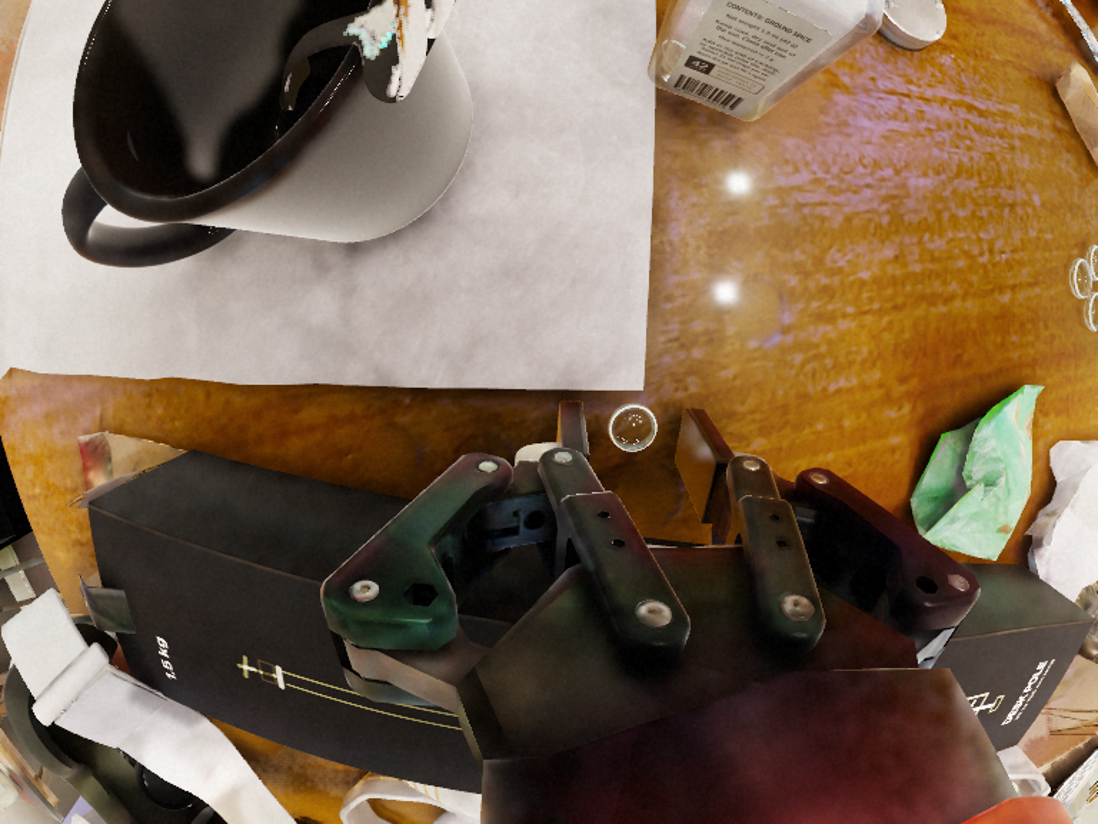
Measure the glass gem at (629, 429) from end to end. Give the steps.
Actual size ≈ 1.7 cm
Edges: (614, 444), (650, 409)
Size in pixels = √((650 - 614)² + (444 - 409)²) = 50 px
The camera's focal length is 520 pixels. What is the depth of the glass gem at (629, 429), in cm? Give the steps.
Depth = focal length · actual size / size in pixels = 520 · 1.7 / 50 = 17.7 cm
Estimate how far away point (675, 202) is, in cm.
16.4
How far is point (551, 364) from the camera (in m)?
0.165
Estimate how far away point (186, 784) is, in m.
0.154
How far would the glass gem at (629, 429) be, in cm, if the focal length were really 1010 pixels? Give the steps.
Depth = focal length · actual size / size in pixels = 1010 · 1.7 / 50 = 34.3 cm
